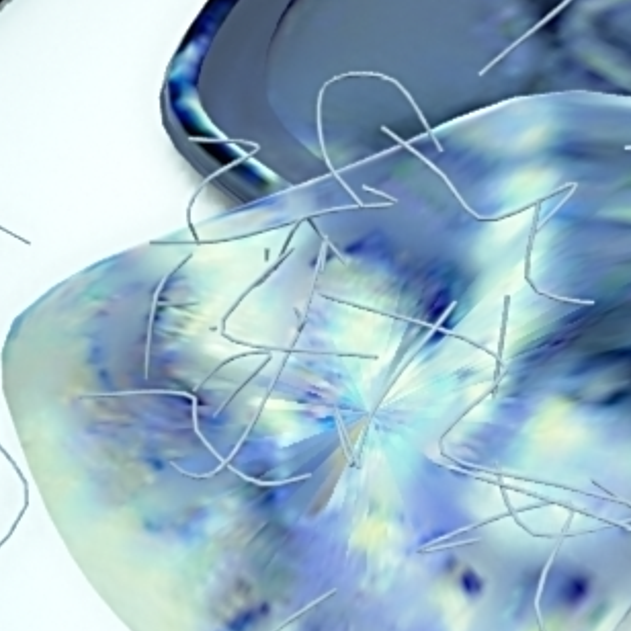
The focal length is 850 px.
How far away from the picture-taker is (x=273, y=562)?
101 millimetres

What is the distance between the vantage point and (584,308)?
0.096 m

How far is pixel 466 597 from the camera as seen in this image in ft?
0.295

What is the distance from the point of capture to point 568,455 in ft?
0.298

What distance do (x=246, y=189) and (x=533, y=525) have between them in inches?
2.79

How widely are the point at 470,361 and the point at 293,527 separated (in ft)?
0.095

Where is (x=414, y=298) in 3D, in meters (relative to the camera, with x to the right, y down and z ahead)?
(0.013, -0.002, 0.107)

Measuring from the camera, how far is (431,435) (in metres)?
0.099

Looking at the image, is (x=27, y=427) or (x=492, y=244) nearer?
(x=492, y=244)

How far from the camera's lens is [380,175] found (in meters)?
0.120

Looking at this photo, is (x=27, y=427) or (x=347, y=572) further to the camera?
(x=27, y=427)

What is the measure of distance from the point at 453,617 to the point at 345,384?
0.032 meters

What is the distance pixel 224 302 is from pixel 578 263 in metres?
0.048

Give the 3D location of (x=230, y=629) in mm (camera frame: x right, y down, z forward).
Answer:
(-10, 37, 101)

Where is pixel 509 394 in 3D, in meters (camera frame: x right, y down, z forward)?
(0.022, 0.009, 0.096)

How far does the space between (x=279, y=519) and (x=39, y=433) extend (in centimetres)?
4.2

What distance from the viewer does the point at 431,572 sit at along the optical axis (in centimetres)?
9.3

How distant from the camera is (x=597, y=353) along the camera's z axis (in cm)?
9.3

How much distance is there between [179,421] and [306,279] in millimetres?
25

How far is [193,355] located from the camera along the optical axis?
0.117 m
